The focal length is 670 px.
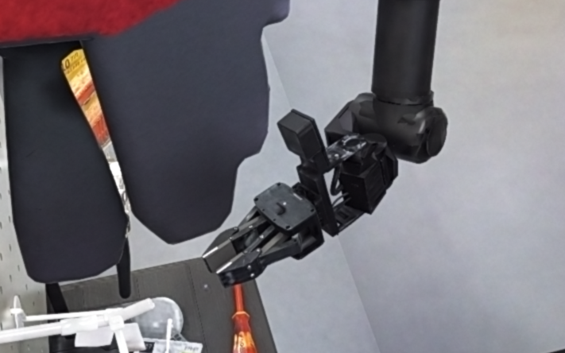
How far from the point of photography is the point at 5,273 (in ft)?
1.60

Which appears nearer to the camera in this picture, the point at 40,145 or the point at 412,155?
the point at 40,145

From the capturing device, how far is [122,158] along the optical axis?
0.14 metres

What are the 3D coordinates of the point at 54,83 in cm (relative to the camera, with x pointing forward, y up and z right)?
(12.6, 1.8, -4.4)

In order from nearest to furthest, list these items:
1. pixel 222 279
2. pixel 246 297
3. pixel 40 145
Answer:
pixel 40 145
pixel 222 279
pixel 246 297

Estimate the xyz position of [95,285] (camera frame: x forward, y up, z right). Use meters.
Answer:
(0.986, -0.162, -0.278)

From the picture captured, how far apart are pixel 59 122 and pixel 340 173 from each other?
71.0 cm

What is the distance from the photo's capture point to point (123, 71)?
0.13 m

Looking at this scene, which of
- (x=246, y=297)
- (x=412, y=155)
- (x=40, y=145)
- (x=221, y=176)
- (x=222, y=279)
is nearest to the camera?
(x=40, y=145)

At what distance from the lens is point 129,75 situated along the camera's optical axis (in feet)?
0.42

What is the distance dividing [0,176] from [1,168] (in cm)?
1.5

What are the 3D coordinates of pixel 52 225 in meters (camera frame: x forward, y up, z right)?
(0.137, -0.010, -0.048)

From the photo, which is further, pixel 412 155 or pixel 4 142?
pixel 412 155

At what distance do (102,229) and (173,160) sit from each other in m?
0.02

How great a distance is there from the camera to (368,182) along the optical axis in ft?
2.69

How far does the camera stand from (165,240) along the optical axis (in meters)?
0.16

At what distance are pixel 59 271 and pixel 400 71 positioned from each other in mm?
726

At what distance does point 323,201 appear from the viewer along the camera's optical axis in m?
0.80

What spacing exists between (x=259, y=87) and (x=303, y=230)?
2.078 ft

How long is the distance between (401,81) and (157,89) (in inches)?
28.58

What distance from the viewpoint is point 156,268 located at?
101.1cm

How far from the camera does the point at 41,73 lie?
0.404 feet
